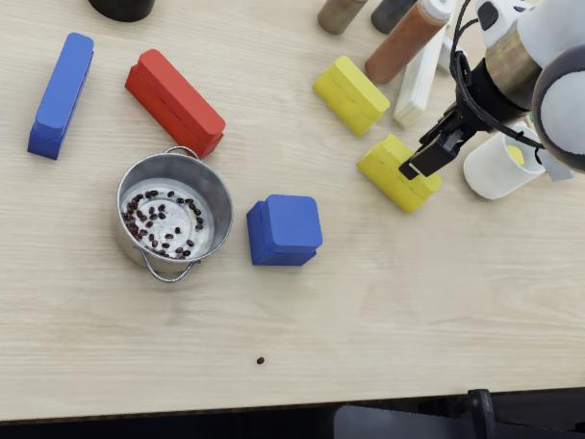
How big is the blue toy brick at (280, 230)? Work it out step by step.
Actual span ≈ 8.4 cm
Edges: (248, 230), (321, 230)
Span in pixels = 321 − 248 = 73 px
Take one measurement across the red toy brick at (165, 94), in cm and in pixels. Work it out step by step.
Actual span ≈ 12.7 cm
Edges: (136, 63), (215, 147)
Span in pixels = √((215 − 136)² + (147 − 63)²) = 115 px
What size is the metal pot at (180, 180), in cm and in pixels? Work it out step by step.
Actual span ≈ 12.4 cm
Edges: (128, 254), (212, 170)
Span in pixels = √((212 − 128)² + (254 − 170)²) = 119 px
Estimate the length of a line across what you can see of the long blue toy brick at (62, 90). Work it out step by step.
Actual span ≈ 13.8 cm
Edges: (39, 155), (83, 35)
Span in pixels = √((83 − 39)² + (155 − 35)²) = 128 px
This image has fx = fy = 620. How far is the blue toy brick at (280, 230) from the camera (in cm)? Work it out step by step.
Distance from the camera = focal length × actual span / span in pixels = 620 × 8.4 / 73 = 71.3 cm
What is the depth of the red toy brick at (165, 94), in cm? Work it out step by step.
Distance from the camera = focal length × actual span / span in pixels = 620 × 12.7 / 115 = 68.5 cm
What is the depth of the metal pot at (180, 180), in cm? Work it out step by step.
Distance from the camera = focal length × actual span / span in pixels = 620 × 12.4 / 119 = 64.6 cm
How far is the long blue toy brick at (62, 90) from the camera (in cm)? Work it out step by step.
Distance from the camera = focal length × actual span / span in pixels = 620 × 13.8 / 128 = 66.8 cm
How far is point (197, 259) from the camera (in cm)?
61.2
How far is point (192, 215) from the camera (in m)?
0.69
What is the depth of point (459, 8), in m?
1.08
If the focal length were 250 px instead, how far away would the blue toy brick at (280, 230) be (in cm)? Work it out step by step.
Distance from the camera = focal length × actual span / span in pixels = 250 × 8.4 / 73 = 28.8 cm
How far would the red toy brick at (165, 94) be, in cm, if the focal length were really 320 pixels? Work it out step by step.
Distance from the camera = focal length × actual span / span in pixels = 320 × 12.7 / 115 = 35.3 cm
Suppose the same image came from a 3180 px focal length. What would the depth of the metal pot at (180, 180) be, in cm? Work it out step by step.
Distance from the camera = focal length × actual span / span in pixels = 3180 × 12.4 / 119 = 331.4 cm
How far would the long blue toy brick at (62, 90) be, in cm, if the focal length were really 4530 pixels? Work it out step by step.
Distance from the camera = focal length × actual span / span in pixels = 4530 × 13.8 / 128 = 488.4 cm
